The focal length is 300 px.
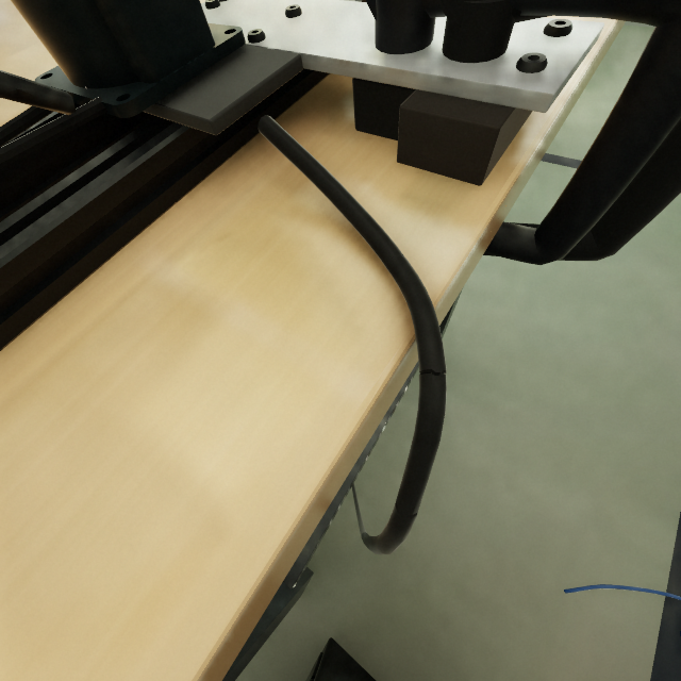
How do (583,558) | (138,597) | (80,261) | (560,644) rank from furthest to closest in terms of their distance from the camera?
(583,558), (560,644), (80,261), (138,597)

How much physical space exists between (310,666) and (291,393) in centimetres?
82.2

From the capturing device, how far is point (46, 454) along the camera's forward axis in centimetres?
8.0

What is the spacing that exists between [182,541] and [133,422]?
3.4cm

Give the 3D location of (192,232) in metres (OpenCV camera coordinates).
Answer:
(-0.057, -0.041, 0.115)

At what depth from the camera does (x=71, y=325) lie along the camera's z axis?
0.100 m

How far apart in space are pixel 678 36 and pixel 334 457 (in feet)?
0.466

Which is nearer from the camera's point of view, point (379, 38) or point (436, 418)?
point (436, 418)

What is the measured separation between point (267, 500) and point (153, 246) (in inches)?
3.98

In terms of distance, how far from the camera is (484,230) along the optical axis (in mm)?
102

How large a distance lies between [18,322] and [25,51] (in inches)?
11.75

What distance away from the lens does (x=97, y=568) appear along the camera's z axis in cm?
6.7

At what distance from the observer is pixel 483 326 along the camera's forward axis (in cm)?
90.6

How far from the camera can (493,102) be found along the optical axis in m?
0.098

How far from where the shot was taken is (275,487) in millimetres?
70

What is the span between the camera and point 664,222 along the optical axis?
3.319ft

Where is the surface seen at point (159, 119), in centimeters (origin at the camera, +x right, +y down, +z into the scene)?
(-7.1, -8.7, 11.8)

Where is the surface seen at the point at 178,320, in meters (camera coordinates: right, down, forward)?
(-0.052, -0.006, 0.096)

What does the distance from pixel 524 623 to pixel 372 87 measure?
886 mm

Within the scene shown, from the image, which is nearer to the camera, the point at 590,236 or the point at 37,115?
the point at 37,115

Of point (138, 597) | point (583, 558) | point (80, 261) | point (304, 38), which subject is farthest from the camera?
point (583, 558)

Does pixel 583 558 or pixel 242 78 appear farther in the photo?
pixel 583 558

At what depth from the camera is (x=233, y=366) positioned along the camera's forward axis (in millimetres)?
86
